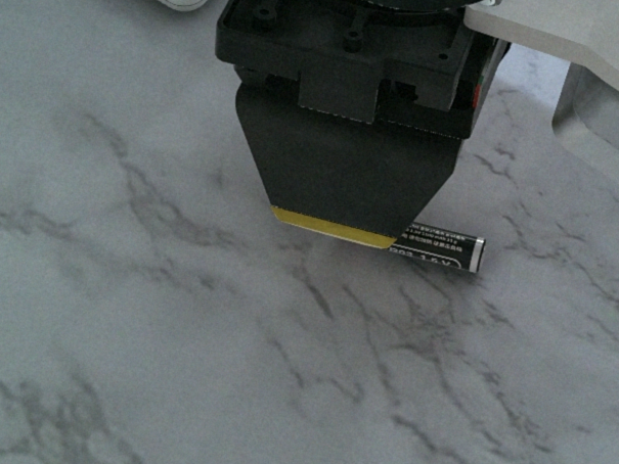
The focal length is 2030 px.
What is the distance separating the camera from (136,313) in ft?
1.903

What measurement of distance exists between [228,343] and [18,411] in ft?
0.201

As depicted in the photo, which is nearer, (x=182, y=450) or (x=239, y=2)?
(x=239, y=2)

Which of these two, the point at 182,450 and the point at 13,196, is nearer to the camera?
the point at 182,450

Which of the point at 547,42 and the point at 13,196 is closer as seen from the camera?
the point at 547,42

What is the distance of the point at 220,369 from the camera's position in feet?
1.871

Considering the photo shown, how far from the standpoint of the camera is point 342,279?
58.7 cm

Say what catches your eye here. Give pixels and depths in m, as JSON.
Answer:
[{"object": "dark battery", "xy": [463, 256], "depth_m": 0.581}]

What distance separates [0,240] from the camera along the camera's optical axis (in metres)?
0.593

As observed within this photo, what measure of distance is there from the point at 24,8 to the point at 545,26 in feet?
0.682

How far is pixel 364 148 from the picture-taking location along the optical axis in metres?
0.528

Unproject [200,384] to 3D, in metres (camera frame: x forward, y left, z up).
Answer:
(0.567, 0.031, -0.043)

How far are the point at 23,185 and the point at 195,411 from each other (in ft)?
0.303

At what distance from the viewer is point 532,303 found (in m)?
0.583

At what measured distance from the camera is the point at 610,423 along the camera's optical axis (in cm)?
56.2

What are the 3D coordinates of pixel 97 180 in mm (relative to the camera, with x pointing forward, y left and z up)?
(605, 63, 15)

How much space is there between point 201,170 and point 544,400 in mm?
125

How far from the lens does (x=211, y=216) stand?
1.963 feet
